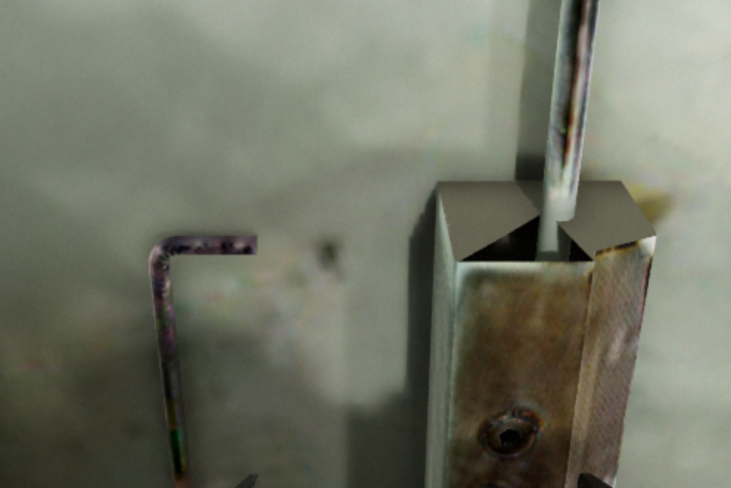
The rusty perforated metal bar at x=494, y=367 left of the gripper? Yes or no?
No

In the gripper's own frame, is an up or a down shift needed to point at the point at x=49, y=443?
Down

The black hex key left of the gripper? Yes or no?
Yes

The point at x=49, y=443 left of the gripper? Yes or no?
Yes

